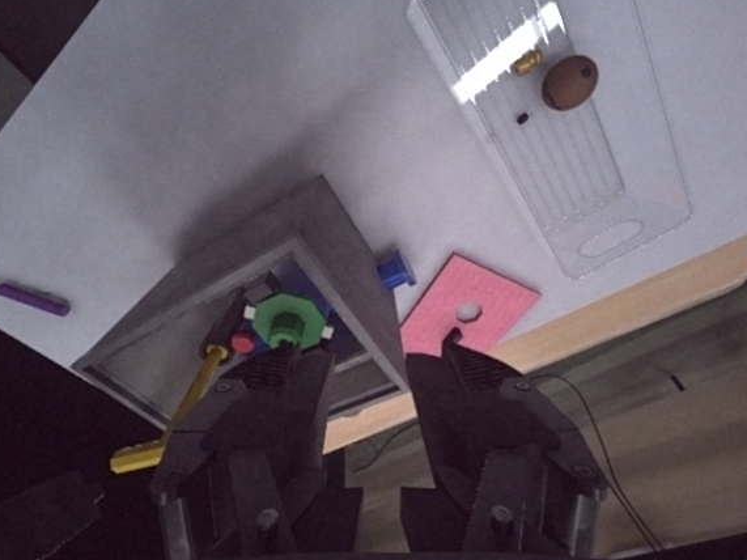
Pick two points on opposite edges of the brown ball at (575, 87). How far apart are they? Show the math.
Physical span ≈ 3.5 cm
Opposite edges: (553, 66), (587, 99)
Span in the image = sqrt((587 - 553)^2 + (99 - 66)^2) = 47 px
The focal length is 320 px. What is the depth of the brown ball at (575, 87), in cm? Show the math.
Depth = focal length * physical span / span in the image = 320 * 3.5 / 47 = 23.8 cm
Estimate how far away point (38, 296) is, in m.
0.371
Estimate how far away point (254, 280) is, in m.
0.256
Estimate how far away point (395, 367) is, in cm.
23.3
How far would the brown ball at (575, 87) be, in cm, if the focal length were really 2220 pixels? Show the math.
Depth = focal length * physical span / span in the image = 2220 * 3.5 / 47 = 165.3 cm
